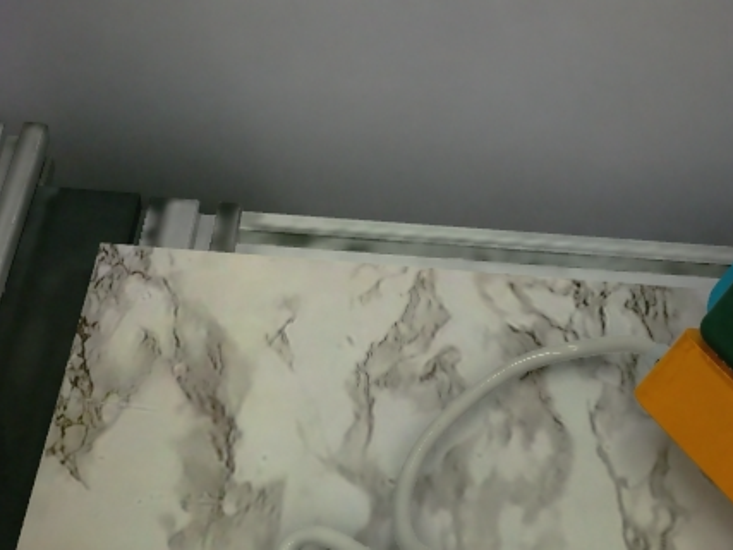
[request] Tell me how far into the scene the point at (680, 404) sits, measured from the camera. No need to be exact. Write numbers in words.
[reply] Fifty-three centimetres.
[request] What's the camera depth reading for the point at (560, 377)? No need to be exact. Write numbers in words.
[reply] Fifty-nine centimetres.
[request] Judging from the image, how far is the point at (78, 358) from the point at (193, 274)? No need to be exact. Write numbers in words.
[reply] Six centimetres.
